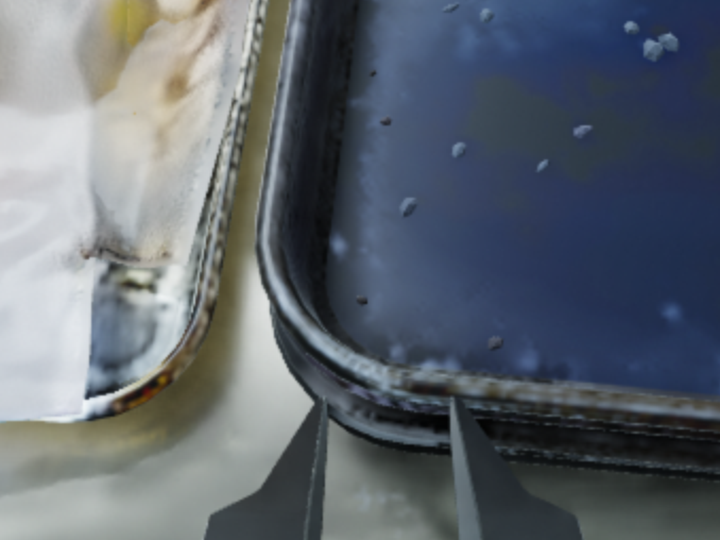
Depth reading at point (35, 109)? Give it in inches. Answer in a sentence.

It's roughly 11.6 in from the lens.

hey which is further back, point (313, 481) or point (49, 251)
Tell me briefly.

Point (49, 251), I'd say.

Of point (54, 536) and point (15, 192), which lies nearer to the camera? Answer in a sentence.

The closer one is point (54, 536).

What's the depth of point (5, 254) in this frame? Give it in inches. Tell me briefly.

Depth: 10.4 in.

Can you tell how far point (595, 103) is from the camera? Give it in inches. Answer in a sentence.

Point (595, 103) sits about 9.1 in away.

Between point (49, 251) and point (54, 536), how far is it? Give it in inches. Answer in a sentence.

They're about 3.6 in apart.

Next, the distance between point (313, 481) and point (35, 109). Give it in inches. Answer in a sentence.

That's roughly 9.6 in.

